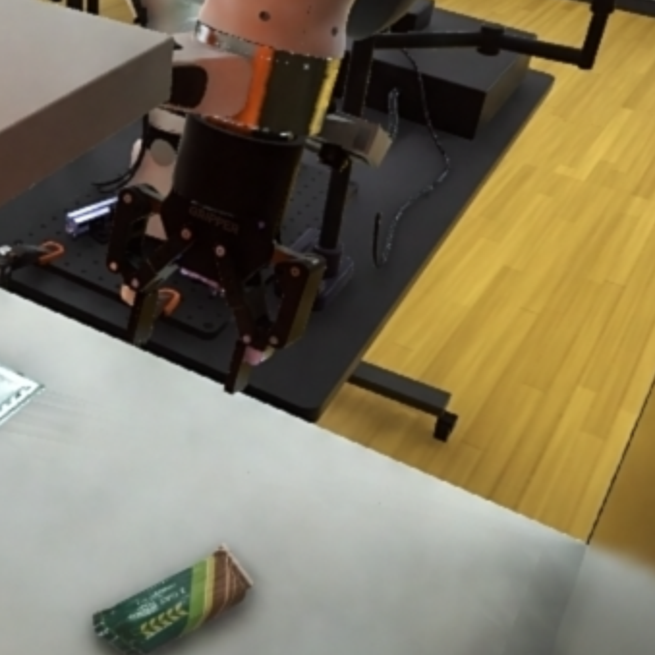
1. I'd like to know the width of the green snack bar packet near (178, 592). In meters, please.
0.045
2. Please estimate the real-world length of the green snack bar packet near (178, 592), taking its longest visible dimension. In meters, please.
0.129
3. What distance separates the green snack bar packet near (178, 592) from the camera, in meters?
0.764
